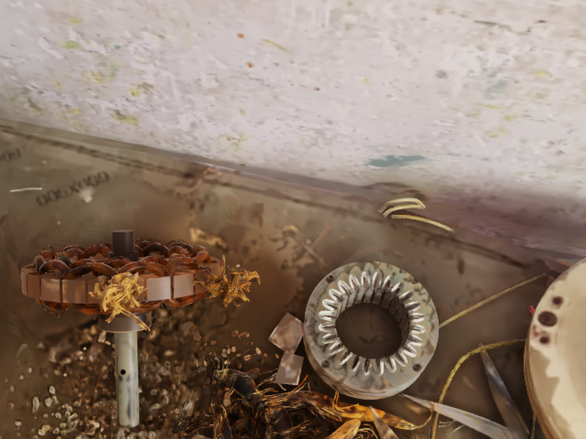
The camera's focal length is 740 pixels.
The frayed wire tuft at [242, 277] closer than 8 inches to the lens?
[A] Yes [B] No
B
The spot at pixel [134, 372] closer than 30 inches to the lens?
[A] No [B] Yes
B
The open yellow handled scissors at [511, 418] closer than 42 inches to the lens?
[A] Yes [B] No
A
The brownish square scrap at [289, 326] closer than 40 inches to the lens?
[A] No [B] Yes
B
